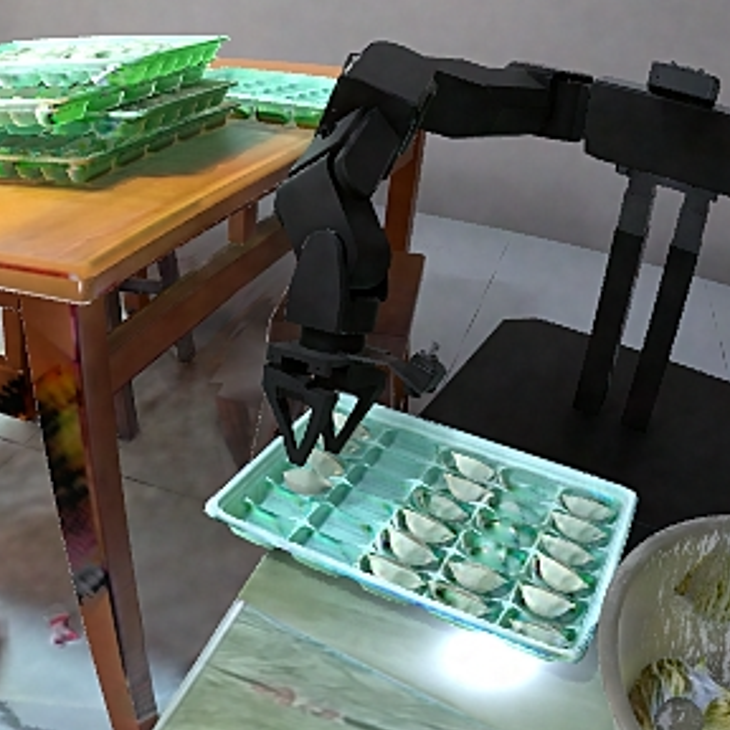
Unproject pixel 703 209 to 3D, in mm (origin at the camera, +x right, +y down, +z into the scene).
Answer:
(533, -258, 1096)

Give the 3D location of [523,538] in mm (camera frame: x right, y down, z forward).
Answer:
(143, 155, 653)

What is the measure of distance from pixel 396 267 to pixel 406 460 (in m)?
0.715

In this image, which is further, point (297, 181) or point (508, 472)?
point (508, 472)

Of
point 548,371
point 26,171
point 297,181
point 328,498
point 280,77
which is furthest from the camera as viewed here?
point 548,371

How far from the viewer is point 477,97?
0.898m

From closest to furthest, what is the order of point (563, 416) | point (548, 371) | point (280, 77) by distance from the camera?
point (280, 77)
point (563, 416)
point (548, 371)

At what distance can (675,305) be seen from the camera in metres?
1.177

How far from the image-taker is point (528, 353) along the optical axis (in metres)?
1.521

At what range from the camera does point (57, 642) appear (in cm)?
107.3

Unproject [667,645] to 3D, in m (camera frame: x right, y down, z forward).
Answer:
(0.235, 0.209, 0.515)

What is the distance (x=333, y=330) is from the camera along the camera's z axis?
23.53 inches

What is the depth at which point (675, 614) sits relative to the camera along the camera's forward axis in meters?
0.515

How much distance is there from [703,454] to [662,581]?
0.850 metres

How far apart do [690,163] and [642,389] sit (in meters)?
0.446

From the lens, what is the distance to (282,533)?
2.084 ft

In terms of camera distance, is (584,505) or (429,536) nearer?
(429,536)

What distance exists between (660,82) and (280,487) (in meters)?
0.697

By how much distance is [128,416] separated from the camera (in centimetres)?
155.3

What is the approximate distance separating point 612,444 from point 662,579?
78.8 cm

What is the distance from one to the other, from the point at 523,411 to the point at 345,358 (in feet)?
2.558

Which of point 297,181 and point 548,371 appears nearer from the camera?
point 297,181

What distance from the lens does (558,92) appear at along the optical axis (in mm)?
1011
